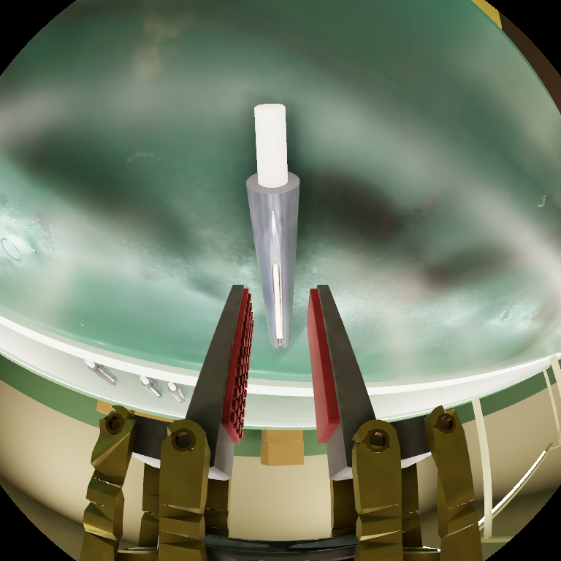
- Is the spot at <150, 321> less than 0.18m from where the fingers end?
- yep
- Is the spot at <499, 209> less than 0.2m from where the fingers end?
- yep
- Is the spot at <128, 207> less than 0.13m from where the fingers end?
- yep
